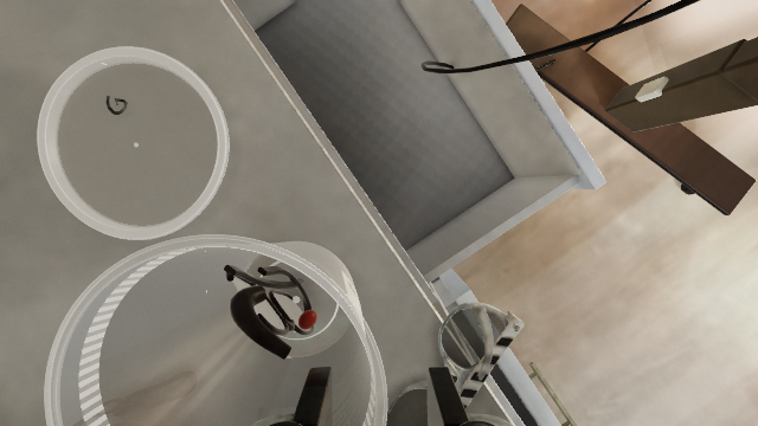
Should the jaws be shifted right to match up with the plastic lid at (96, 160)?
no
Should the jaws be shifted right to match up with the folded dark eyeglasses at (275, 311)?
no
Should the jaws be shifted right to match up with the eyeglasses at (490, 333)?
yes
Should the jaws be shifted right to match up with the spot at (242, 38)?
no
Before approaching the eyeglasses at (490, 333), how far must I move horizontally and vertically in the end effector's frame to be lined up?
right: 6.8 cm / down: 2.1 cm
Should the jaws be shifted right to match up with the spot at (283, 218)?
no
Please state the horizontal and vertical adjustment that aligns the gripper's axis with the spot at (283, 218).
left: 6.2 cm / up: 4.7 cm
